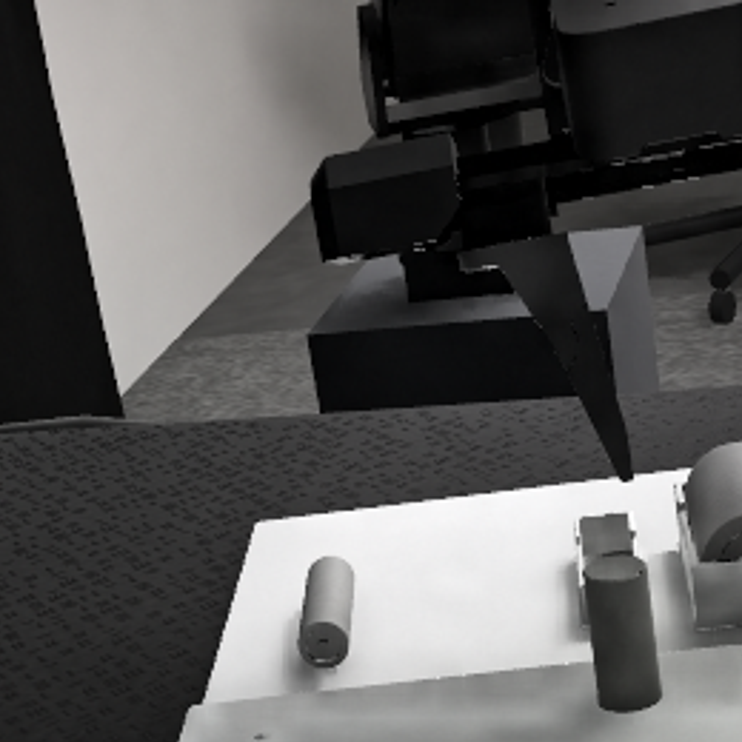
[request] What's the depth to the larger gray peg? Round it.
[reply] 51 cm
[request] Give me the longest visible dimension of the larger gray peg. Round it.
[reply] 4 cm
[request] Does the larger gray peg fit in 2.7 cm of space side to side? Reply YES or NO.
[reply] YES
